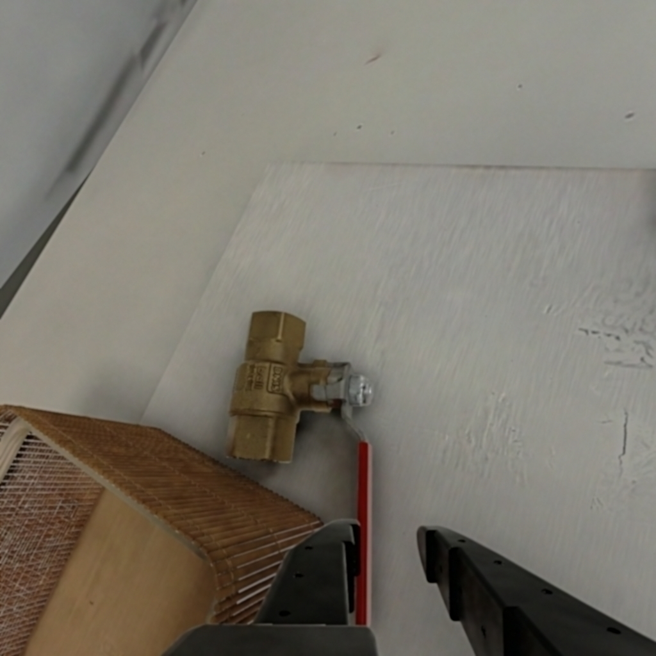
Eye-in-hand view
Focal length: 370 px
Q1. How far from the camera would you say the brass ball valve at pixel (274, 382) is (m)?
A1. The camera is 0.147 m from the brass ball valve at pixel (274, 382).

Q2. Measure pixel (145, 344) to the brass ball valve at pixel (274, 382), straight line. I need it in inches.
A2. Around 5.0 in, point to point.

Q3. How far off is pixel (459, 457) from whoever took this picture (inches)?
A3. Close to 5.4 in.

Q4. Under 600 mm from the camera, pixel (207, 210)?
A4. yep

